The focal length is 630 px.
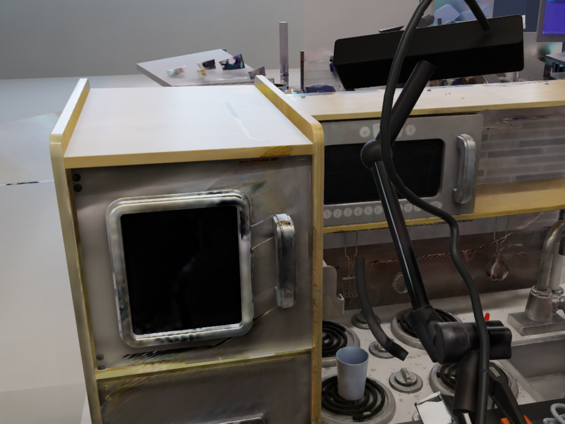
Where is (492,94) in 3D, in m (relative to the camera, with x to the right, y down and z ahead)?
(0.344, -0.192, 1.028)

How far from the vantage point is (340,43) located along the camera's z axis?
0.566 metres

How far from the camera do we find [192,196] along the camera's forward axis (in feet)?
2.195

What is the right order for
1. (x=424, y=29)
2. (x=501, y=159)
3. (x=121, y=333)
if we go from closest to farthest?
(x=424, y=29) → (x=121, y=333) → (x=501, y=159)

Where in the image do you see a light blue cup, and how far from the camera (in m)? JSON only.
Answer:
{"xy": [354, 387], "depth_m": 0.919}

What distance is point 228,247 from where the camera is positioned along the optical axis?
69.9 centimetres

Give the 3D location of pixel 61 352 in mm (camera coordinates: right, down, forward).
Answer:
(-733, 466, 2088)

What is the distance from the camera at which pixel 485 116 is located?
110.8 cm

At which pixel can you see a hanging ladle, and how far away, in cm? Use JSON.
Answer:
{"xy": [496, 266], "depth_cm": 118.6}

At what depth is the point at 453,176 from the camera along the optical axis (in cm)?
98.2

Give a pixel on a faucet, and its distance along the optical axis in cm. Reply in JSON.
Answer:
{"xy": [560, 225], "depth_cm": 110.0}

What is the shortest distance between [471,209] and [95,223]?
609 millimetres

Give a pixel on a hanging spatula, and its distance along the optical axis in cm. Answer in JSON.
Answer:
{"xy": [344, 295], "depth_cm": 113.0}

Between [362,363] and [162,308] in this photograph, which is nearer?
[162,308]

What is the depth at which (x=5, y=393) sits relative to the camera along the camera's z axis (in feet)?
6.184

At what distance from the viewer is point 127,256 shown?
2.227 ft

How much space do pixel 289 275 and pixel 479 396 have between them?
29.4 centimetres

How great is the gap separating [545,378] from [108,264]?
0.821 metres

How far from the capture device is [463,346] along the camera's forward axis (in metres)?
0.458

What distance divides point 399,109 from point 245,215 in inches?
8.53

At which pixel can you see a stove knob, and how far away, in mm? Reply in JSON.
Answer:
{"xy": [400, 379], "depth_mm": 989}
